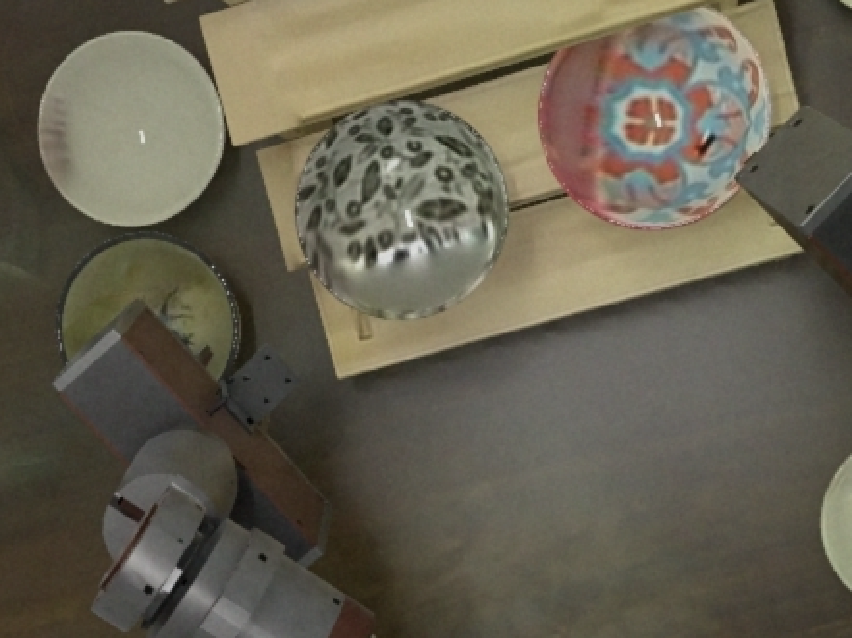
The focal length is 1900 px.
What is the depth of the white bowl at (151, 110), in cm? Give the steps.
True span ≈ 11.1 cm
Opposite edges: (63, 61), (198, 196)
Span in pixels = √((198 - 63)² + (196 - 61)²) = 191 px
Distance from the camera = focal length · true span / span in pixels = 1900 · 11.1 / 191 = 110.4 cm
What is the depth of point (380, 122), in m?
1.011
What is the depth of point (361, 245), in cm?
104.2
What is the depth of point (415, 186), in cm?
104.4
